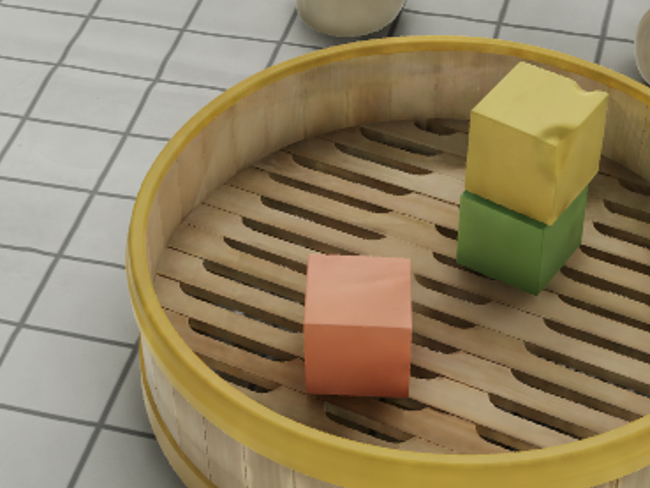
Input: dist the yellow cube at 529,164 to the green cube at 497,240?
Output: Approx. 37 millimeters.
Input: dist the bun at 330,2 to the orange cube at 340,310?
Output: Approx. 241 millimeters.
Input: dist the surface at 94,71 to the surface at 259,365?
Output: Approx. 225 millimeters.
Input: dist the surface at 550,457 to the surface at 561,101?
Output: Approx. 135 millimeters.
Input: dist the surface at 282,87 to the surface at 103,32?
Output: Approx. 157 millimeters.
Input: Find the depth of the green cube at 497,240.
Output: Approx. 550 millimeters.
Input: Which of these two is further from the camera: the yellow cube at 529,164, the surface at 131,115?
Output: The surface at 131,115.
